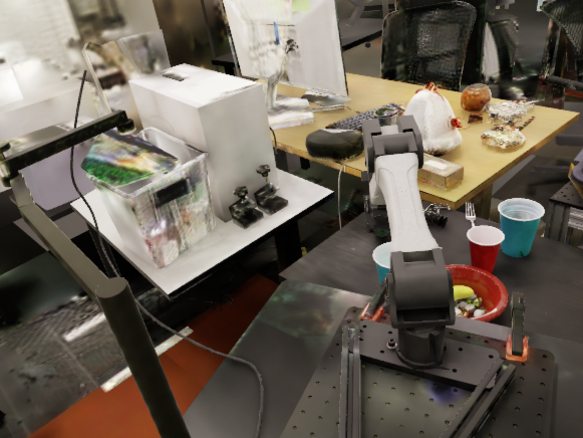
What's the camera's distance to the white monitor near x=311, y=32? The image puts the white monitor near x=311, y=32 at a depth of 5.9ft.
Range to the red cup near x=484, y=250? The camera sees the red cup near x=484, y=250 at a depth of 3.5ft.
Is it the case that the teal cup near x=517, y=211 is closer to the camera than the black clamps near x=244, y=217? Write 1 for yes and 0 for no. 1
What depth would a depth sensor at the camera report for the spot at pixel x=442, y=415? Along the camera's viewing axis, the spot at pixel x=442, y=415 is 2.1ft out.
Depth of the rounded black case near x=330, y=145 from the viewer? The camera's distance to the rounded black case near x=330, y=145 comes out to 5.4ft.
